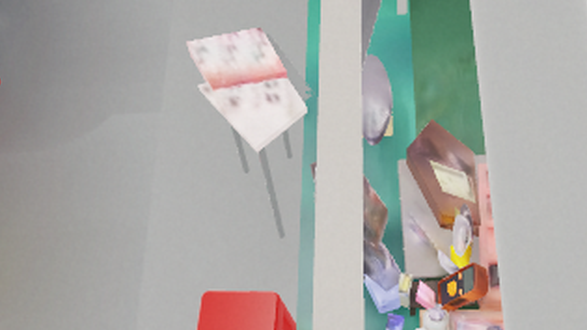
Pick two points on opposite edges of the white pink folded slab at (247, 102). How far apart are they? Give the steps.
True size ≈ 23.0 cm
Opposite edges: (227, 121), (273, 80)
Apparent size = sqrt((273 - 227)^2 + (121 - 80)^2) = 62 px
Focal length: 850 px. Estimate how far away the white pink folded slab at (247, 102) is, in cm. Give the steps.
Distance from the camera = focal length * true size / apparent size = 850 * 23.0 / 62 = 315.3 cm
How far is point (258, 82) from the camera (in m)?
3.06
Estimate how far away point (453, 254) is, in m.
2.49
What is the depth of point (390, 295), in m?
2.53
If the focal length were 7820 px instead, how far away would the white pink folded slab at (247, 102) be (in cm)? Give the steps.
Distance from the camera = focal length * true size / apparent size = 7820 * 23.0 / 62 = 2901.0 cm
